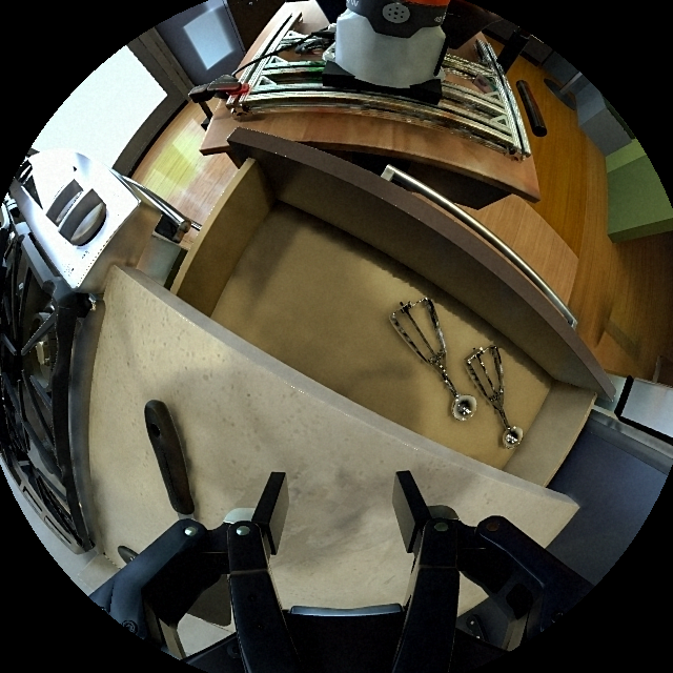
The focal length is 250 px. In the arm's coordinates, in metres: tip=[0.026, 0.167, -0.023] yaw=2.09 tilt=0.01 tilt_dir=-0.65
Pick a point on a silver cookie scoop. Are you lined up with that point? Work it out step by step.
Silver cookie scoop: pixel (463, 404)
Where the gripper would land: (340, 434)
Offset right in the image ~ 0.197 m
Offset up in the image ~ -0.053 m, ignoring height (the point only appears above the landing spot because of the viewpoint)
Image right, in the arm's axes = (cos(yaw), sin(yaw)) = (cos(2.09), sin(2.09)) = (-0.496, 0.868)
Image up, in the arm's axes = (-sin(yaw), cos(yaw)) = (-0.868, -0.496)
Move = offset right * image right + offset up * image up = 0.197 * (-0.496, 0.868) + (-0.053) * (-0.868, -0.496) = (-0.052, 0.197) m
New position = tip + move = (0.026, 0.167) + (-0.052, 0.197) = (-0.026, 0.364) m
Distance to move = sqrt((-0.052)**2 + 0.197**2) = 0.204 m
Lined up (within 0.02 m)? 0.204 >= 0.02, so no
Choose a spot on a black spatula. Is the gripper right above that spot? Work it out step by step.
Black spatula: pixel (169, 473)
Where the gripper would land: (340, 434)
Offset right in the image ~ -0.146 m
Offset up in the image ~ -0.046 m
Image right, in the arm's axes = (cos(yaw), sin(yaw)) = (cos(2.09), sin(2.09)) = (-0.496, 0.868)
Image up, in the arm's axes = (-sin(yaw), cos(yaw)) = (-0.868, -0.496)
Move = offset right * image right + offset up * image up = -0.146 * (-0.496, 0.868) + (-0.046) * (-0.868, -0.496) = (0.112, -0.104) m
New position = tip + move = (0.026, 0.167) + (0.112, -0.104) = (0.138, 0.063) m
Distance to move = sqrt(0.112**2 + (-0.104)**2) = 0.153 m
Lined up (within 0.02 m)? 0.153 >= 0.02, so no
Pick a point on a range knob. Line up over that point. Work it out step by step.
Range knob: pixel (93, 209)
Where the gripper would land: (340, 434)
Offset right in the image ~ -0.233 m
Offset up in the image ~ 0.194 m
Image right, in the arm's axes = (cos(yaw), sin(yaw)) = (cos(2.09), sin(2.09)) = (-0.496, 0.868)
Image up, in the arm's axes = (-sin(yaw), cos(yaw)) = (-0.868, -0.496)
Move = offset right * image right + offset up * image up = -0.233 * (-0.496, 0.868) + 0.194 * (-0.868, -0.496) = (-0.053, -0.298) m
New position = tip + move = (0.026, 0.167) + (-0.053, -0.298) = (-0.027, -0.131) m
Distance to move = sqrt((-0.053)**2 + (-0.298)**2) = 0.303 m
Already lined up (within 0.02 m)? 0.303 >= 0.02, so no
